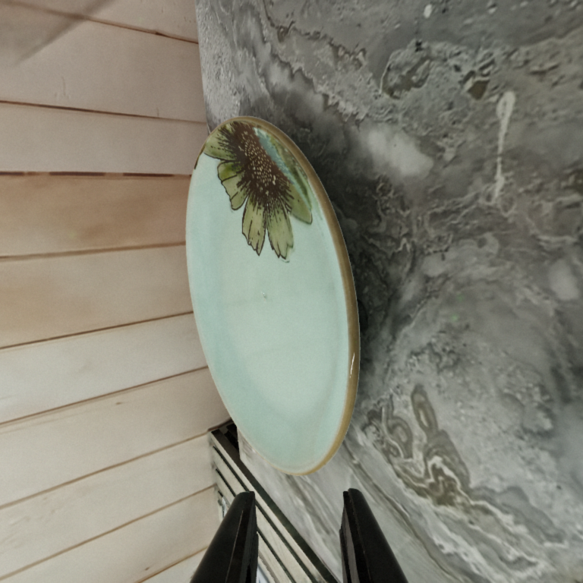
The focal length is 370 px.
Question: How far to go forward till I'm level with the surface at (389, 394)?
Answer: 67 mm

Question: Relative to the gripper's current aim, how far over and up or down is the pale green plate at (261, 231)?
Answer: left 24 mm and up 36 mm

Question: How far am I from the surface at (347, 156), measured at the fingertips?
Answer: 133 mm

